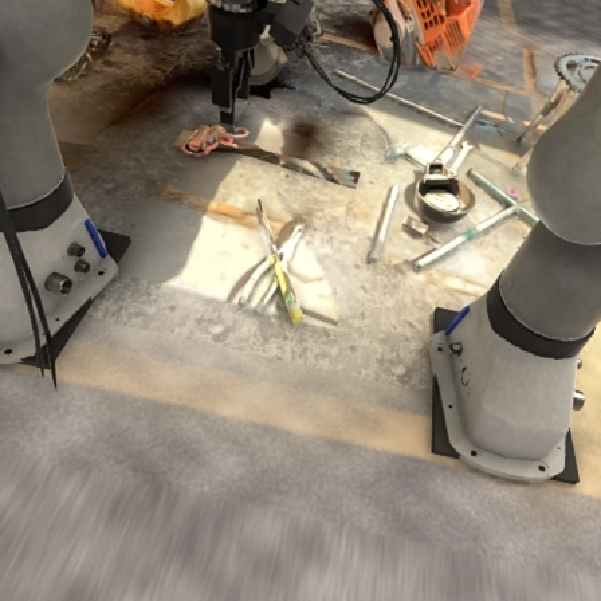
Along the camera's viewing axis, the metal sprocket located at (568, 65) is 78 cm out.
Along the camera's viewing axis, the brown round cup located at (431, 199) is 77 cm out.
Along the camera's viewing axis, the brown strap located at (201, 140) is 81 cm out.
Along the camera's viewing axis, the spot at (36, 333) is 50 cm out.
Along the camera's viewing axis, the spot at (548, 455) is 53 cm out.
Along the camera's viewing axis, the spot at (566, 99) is 74 cm out.
